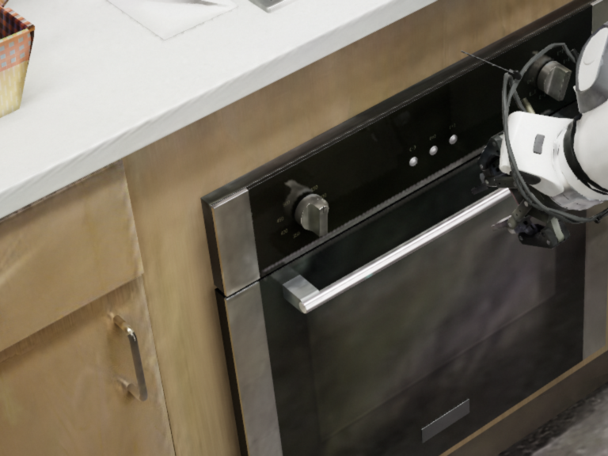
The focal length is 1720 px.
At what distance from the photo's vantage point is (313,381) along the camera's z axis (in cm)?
201.7

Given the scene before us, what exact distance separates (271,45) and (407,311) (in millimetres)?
457

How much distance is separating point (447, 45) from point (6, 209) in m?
0.570

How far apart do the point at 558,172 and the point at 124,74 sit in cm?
44.7

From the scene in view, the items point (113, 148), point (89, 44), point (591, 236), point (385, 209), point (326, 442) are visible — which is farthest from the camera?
point (591, 236)

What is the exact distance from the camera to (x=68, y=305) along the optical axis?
173.1cm

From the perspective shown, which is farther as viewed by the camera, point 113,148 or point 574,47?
point 574,47

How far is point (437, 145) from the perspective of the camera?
6.397 ft

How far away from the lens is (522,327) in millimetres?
2241

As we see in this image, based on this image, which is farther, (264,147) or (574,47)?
(574,47)

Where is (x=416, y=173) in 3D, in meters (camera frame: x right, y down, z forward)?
(0.128, -0.062, 1.951)

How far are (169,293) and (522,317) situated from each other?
584 mm

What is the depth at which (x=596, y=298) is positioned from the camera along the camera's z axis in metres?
2.320

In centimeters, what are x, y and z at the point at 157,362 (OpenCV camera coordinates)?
(-16.0, 14.7, 186.8)

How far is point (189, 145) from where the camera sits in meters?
1.748

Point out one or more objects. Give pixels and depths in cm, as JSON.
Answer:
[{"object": "oven knob", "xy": [308, 207], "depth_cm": 183.8}]

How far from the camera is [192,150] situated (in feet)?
5.753

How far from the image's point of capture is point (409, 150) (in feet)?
6.312
